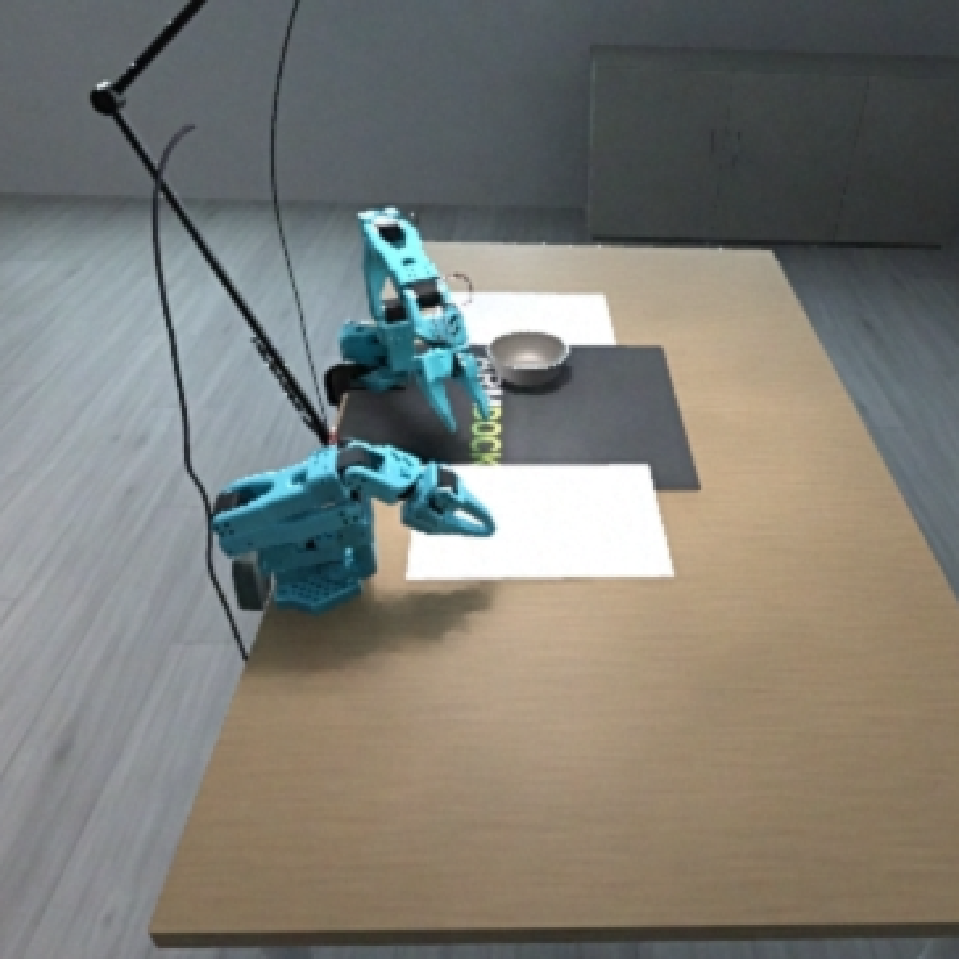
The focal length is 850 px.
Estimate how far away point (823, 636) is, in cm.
88.6
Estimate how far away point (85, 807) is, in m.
1.503
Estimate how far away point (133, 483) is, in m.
2.238
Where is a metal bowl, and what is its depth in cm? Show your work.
Position in the image: (528, 362)
Opposite edges: (490, 356), (566, 356)
Size in pixels = 566 - 490 = 76 px
Physical size ≈ 11.6 cm
Distance = focal length × physical size / size in pixels = 850 × 11.6 / 76 = 129.7 cm
